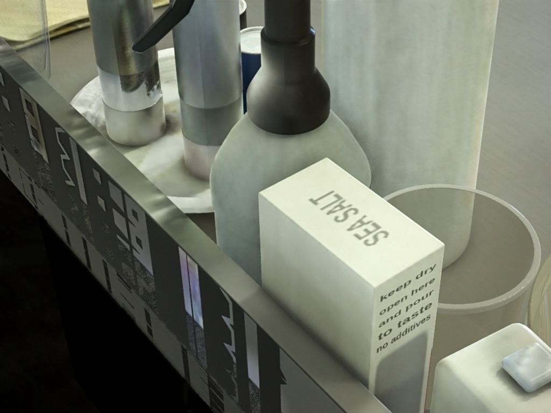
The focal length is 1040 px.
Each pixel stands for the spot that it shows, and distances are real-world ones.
distance from pixel <242, 226> to pixel <103, 372>:
98.0 centimeters
more distant of pixel <308, 340> / pixel <350, 125>:
Pixel <350, 125>
pixel <274, 243> depth from viewpoint:
56.3 centimeters
depth reading for pixel <343, 322>:
53.8 centimeters
closest to lens, pixel <504, 13> or pixel <242, 226>:
Pixel <242, 226>
measured depth of pixel <103, 372>:
154.6 centimeters
pixel <343, 322> distance from pixel <350, 125>:
17.3 centimeters
